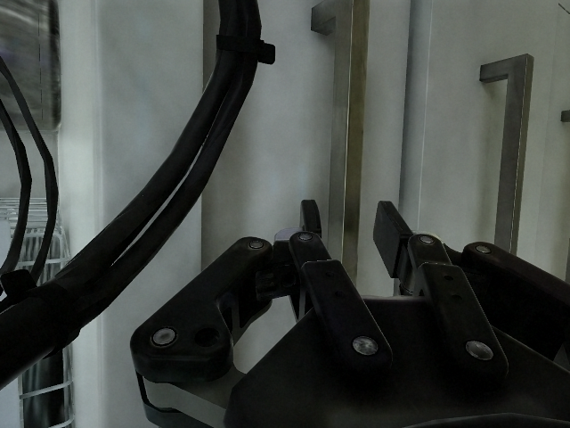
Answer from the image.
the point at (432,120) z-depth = 0.237 meters
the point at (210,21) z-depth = 0.157 meters
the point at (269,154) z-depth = 0.181 meters
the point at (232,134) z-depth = 0.168 meters
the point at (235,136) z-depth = 0.169 meters
